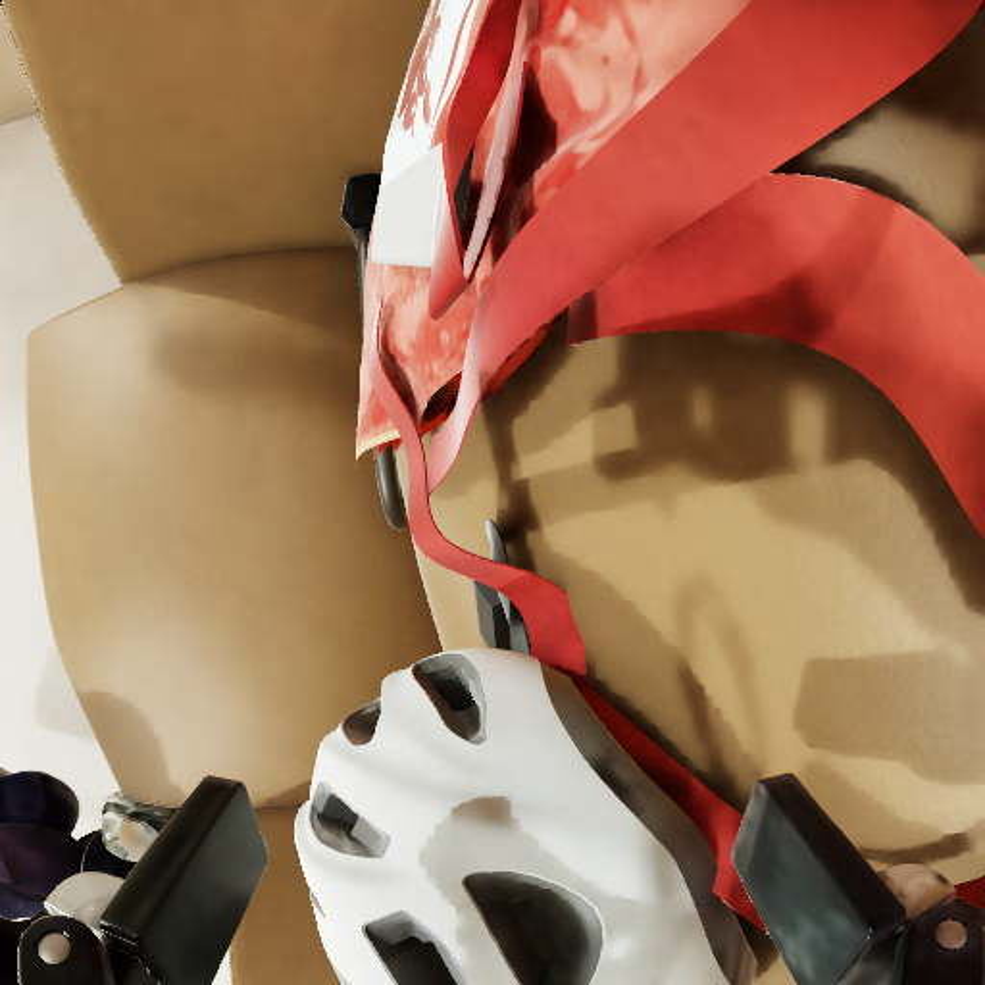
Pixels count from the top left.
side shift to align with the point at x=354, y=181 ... Left: 10.9 cm
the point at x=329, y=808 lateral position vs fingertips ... Left: 5.9 cm
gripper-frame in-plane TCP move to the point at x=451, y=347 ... Left: 1.3 cm, then up: 8.9 cm
